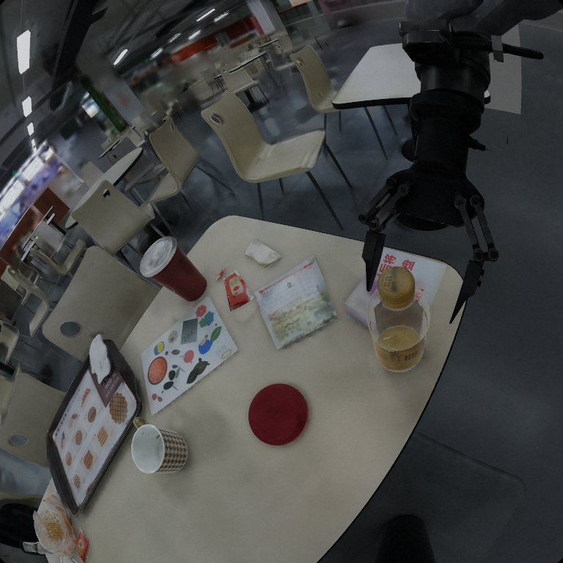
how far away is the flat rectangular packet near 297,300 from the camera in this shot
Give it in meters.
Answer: approx. 0.432 metres
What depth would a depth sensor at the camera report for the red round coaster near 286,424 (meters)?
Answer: approx. 0.329 metres
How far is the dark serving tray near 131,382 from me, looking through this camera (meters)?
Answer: approx. 0.457 metres
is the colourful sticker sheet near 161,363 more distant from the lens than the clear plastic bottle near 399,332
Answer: yes
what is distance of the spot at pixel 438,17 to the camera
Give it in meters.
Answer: approx. 0.127 metres
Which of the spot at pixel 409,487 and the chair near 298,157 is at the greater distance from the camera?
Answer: the chair near 298,157
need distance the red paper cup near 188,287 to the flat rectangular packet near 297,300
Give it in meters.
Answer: approx. 0.216 metres
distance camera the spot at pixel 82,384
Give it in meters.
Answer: approx. 0.545 metres
